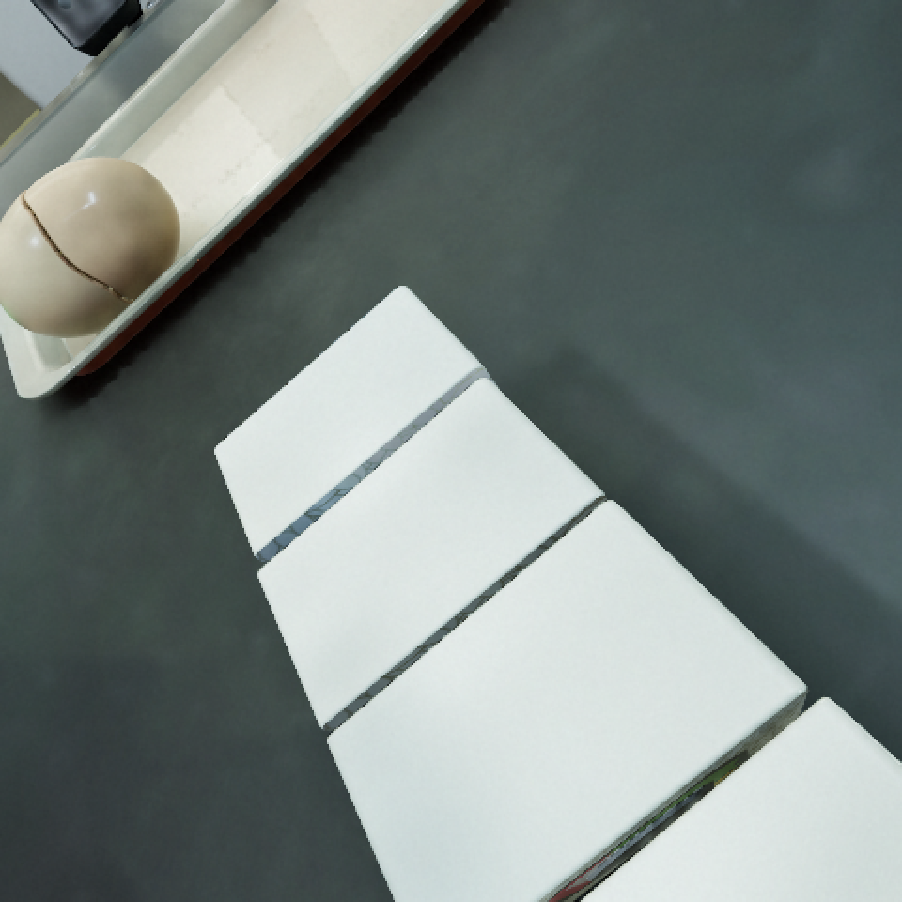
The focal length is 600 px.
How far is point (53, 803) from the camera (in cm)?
12.4
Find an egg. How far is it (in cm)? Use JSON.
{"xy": [96, 200], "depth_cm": 16.2}
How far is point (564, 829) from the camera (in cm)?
4.7
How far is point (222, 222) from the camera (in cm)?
17.5
